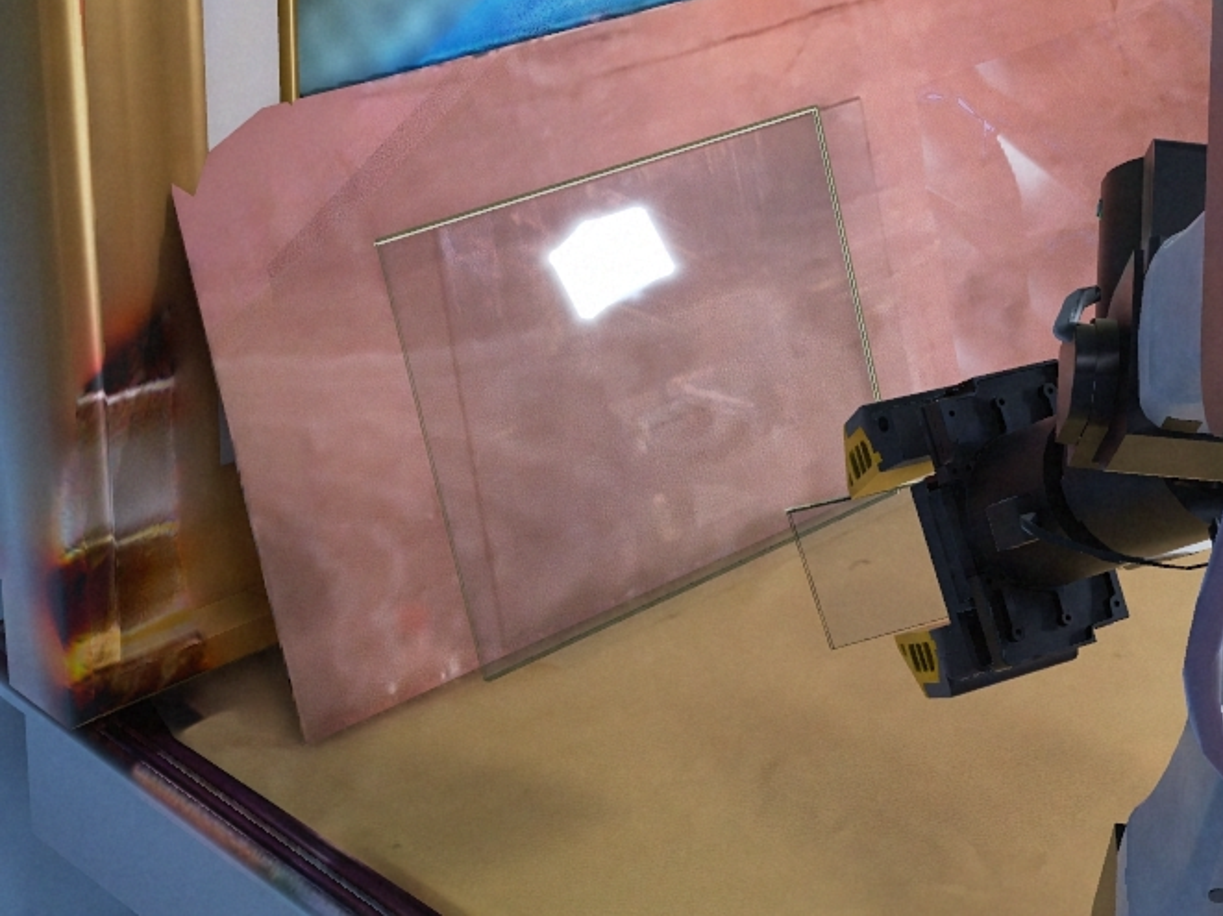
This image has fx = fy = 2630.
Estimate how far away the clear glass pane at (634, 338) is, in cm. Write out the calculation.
Physical size ≈ 18.6 cm
Edges: (584, 175), (708, 581)
Apparent size = √((708 − 584)² + (581 − 175)²) = 425 px
Depth = focal length × physical size / apparent size = 2630 × 18.6 / 425 = 115.1 cm
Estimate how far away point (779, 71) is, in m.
1.186
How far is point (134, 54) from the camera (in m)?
0.938
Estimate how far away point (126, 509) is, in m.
1.004
